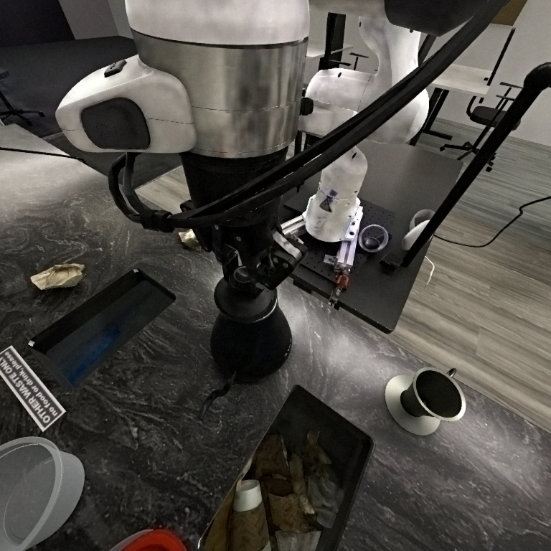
Q: Please tell me how long the beige crumpled paper located at (x=48, y=278) is.
(a) 20.1 centimeters (b) 10.3 centimeters
A: (b) 10.3 centimeters
Q: Give your best guess for how wide the beige crumpled paper located at (x=48, y=278) is.
(a) 4.4 centimeters (b) 9.5 centimeters
A: (a) 4.4 centimeters
Q: What's the camera's distance to the flared metallic container located at (x=429, y=392)?
(a) 19.1 centimeters (b) 39.3 centimeters (c) 4.5 centimeters (d) 9.3 centimeters
A: (b) 39.3 centimeters
Q: Depth to the black kettle located at (x=235, y=341), please.
(a) 35.2 centimeters (b) 4.6 centimeters (c) 9.1 centimeters (d) 17.9 centimeters
A: (a) 35.2 centimeters
